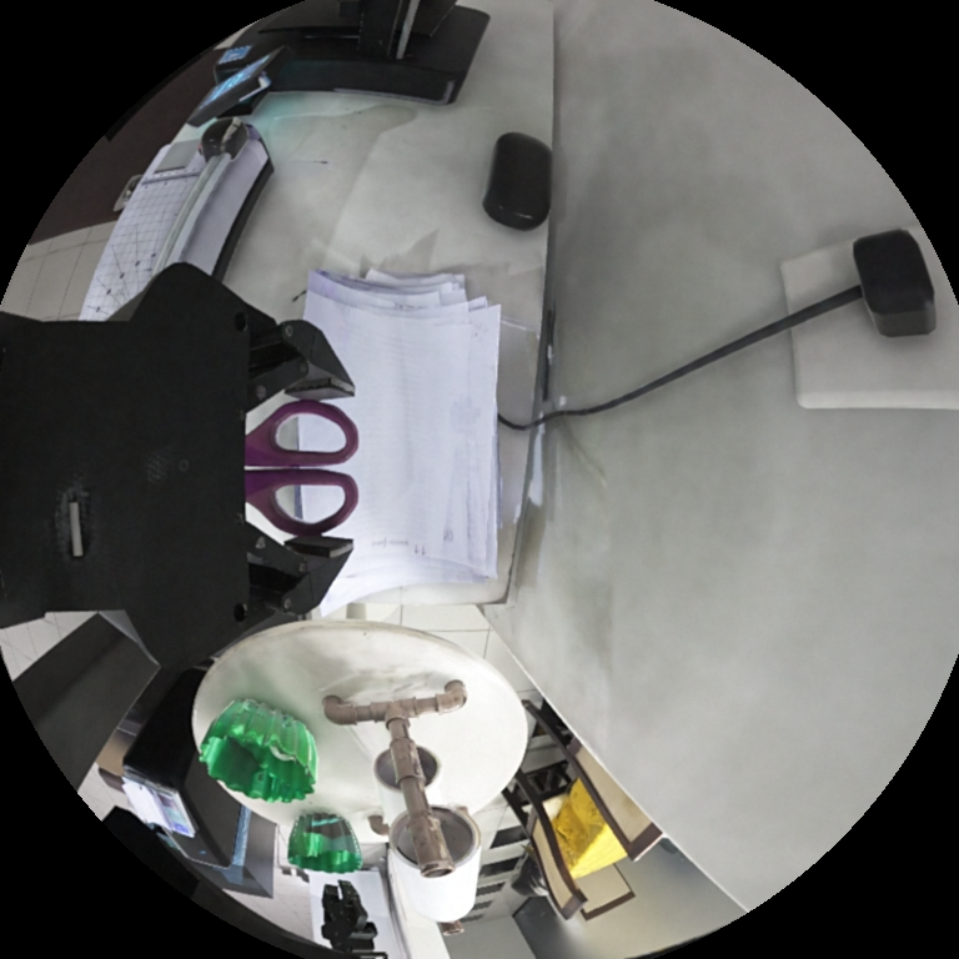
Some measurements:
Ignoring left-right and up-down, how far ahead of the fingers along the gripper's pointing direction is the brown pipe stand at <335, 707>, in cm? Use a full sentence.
Along where the gripper points, the separation between its tips and the brown pipe stand is 19.2 cm.
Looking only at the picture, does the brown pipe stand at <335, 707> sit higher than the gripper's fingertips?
No.
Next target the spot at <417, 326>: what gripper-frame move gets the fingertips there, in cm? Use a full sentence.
The end effector reaches the spot at <417, 326> with its fingertips after moving 0.2 cm to the right, 12.1 cm up and 11.9 cm forward.
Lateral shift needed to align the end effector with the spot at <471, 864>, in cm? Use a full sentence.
The side-to-side move that centers the gripper on the spot at <471, 864> is 5.7 cm to the right.
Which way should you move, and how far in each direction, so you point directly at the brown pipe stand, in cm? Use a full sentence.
Centering the claw on the brown pipe stand means moving it 15.3 cm to the left and 32.1 cm down.
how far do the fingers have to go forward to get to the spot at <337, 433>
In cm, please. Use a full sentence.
Ignoring sideways offset, the spot at <337, 433> is ahead of the fingertips along the approach axis by 7.9 cm.
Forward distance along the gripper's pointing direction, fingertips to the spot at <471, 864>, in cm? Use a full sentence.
Moving straight along its axis, the tool tip reaches the level of the spot at <471, 864> after 4.0 cm.
